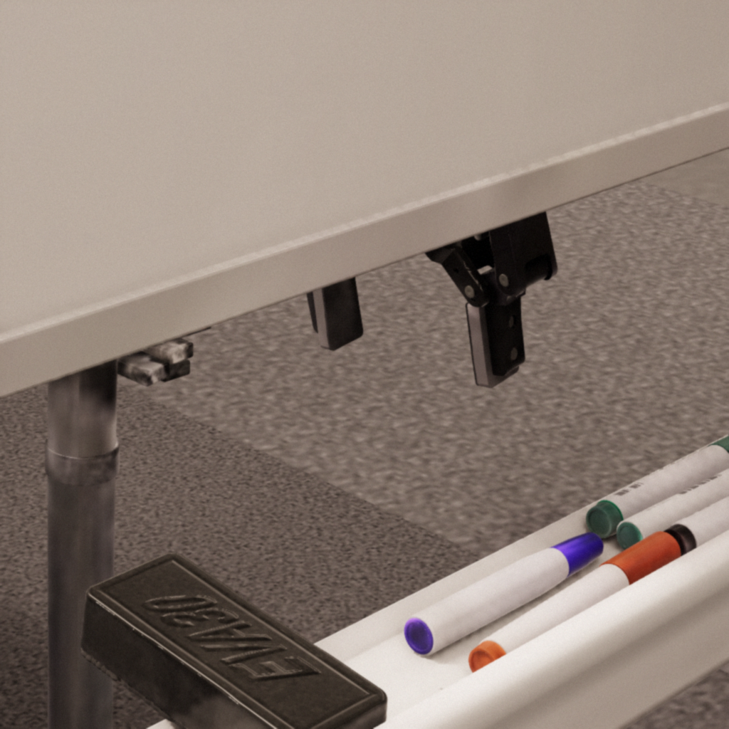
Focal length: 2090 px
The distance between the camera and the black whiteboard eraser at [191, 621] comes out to 32 inches.
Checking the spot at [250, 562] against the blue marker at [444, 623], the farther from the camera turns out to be the spot at [250, 562].
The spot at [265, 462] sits 109 inches from the camera.
